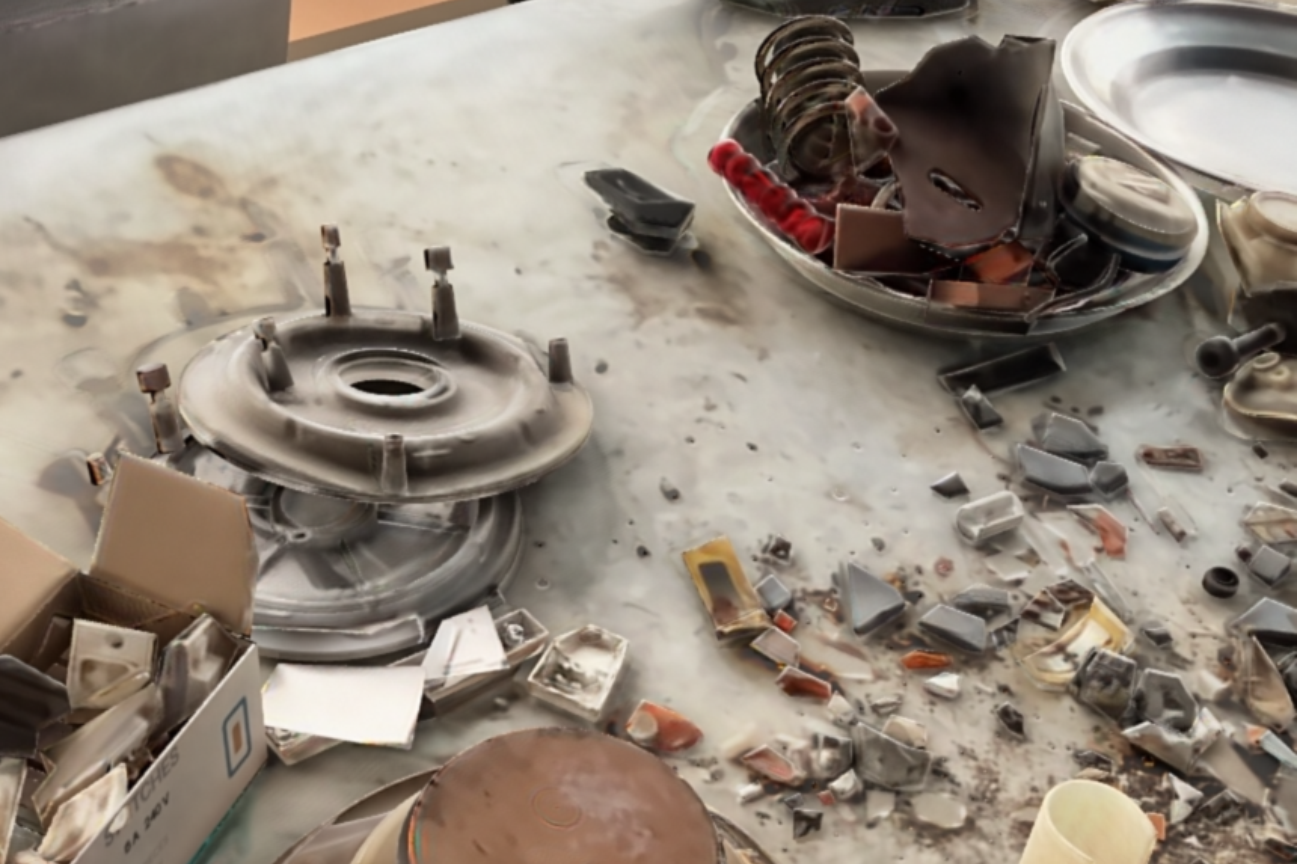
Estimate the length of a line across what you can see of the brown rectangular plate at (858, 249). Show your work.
Real span ~ 2.9 cm
Opposite edges: (897, 274), (900, 211)
Span in pixels = sqrt((900 - 897)**2 + (274 - 211)**2) = 63 px
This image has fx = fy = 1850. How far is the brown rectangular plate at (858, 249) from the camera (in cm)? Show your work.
Depth = focal length * real span / span in pixels = 1850 * 2.9 / 63 = 85.2 cm
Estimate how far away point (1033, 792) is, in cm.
64.7
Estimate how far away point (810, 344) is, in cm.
85.0
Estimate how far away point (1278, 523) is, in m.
0.768
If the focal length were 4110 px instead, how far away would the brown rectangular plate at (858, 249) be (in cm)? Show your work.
Depth = focal length * real span / span in pixels = 4110 * 2.9 / 63 = 189.2 cm
